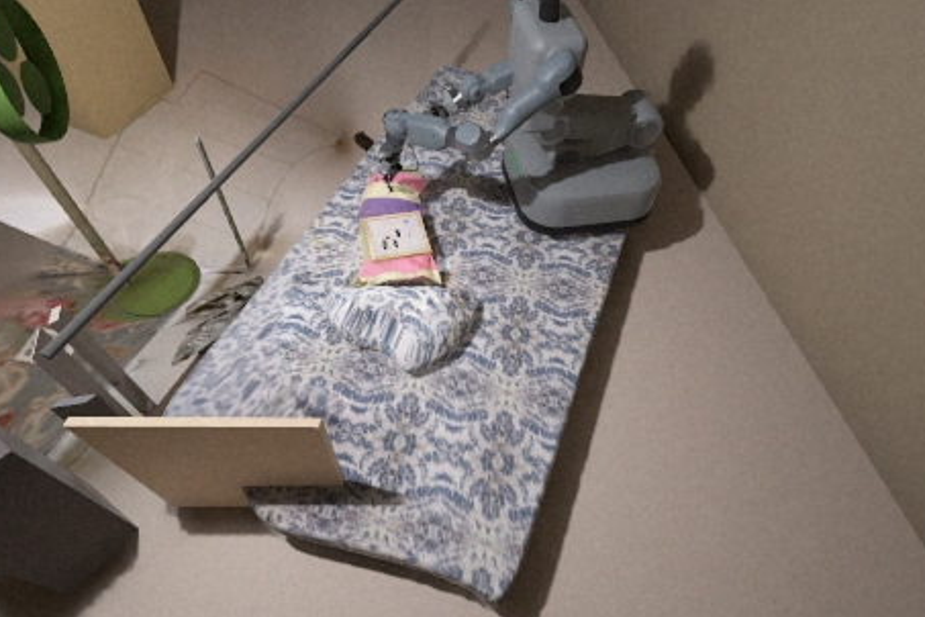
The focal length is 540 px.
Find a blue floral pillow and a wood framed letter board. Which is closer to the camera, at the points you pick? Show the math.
Blue floral pillow: pixel (429, 319), depth ~ 190.6 cm
Wood framed letter board: pixel (388, 223), depth ~ 216.5 cm
Depths: 190.6 < 216.5
Closer: blue floral pillow
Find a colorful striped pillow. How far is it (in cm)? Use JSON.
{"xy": [409, 268], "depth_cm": 207.2}
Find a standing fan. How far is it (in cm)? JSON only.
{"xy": [45, 84], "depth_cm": 167.9}
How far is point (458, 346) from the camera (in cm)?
197.8
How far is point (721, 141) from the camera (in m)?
2.648
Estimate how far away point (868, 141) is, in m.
1.902
